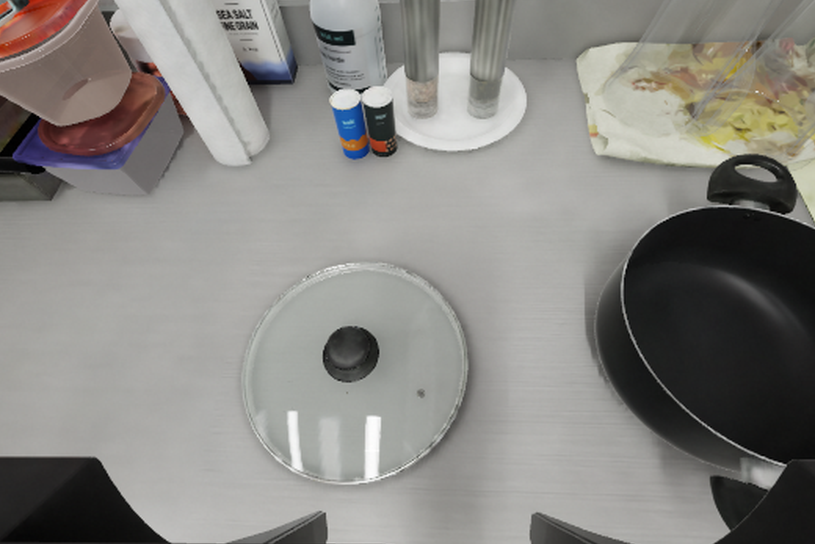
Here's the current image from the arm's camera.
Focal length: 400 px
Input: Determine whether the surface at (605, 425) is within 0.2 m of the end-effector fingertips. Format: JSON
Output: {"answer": false}
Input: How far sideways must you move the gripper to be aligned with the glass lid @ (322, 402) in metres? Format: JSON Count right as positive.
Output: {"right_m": -0.100}
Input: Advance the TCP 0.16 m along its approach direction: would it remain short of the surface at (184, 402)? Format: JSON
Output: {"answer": true}
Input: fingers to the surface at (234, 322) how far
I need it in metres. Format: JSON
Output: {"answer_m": 0.401}
